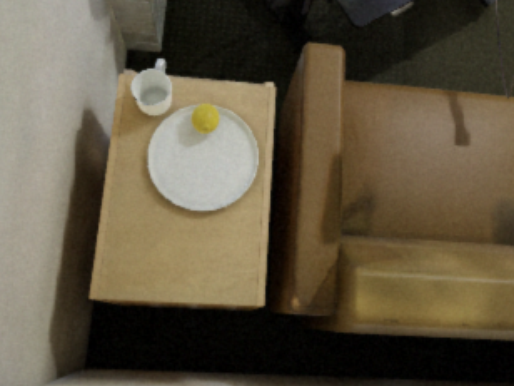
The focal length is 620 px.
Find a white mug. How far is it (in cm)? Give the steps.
Position in the image: (154, 96)
Opposite edges: (146, 70), (159, 114)
Span in the image = √((159 − 146)² + (114 − 70)²) = 46 px
Actual span ≈ 11.0 cm
Depth = focal length × actual span / span in the image = 620 × 11.0 / 46 = 148.3 cm
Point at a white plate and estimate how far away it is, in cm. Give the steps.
Position in the image: (221, 177)
Opposite edges: (146, 157), (258, 157)
Span in the image = 258 − 146 = 112 px
Actual span ≈ 26.8 cm
Depth = focal length × actual span / span in the image = 620 × 26.8 / 112 = 148.4 cm
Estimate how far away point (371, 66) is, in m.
2.457
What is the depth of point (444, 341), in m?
2.214
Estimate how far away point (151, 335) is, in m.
2.077
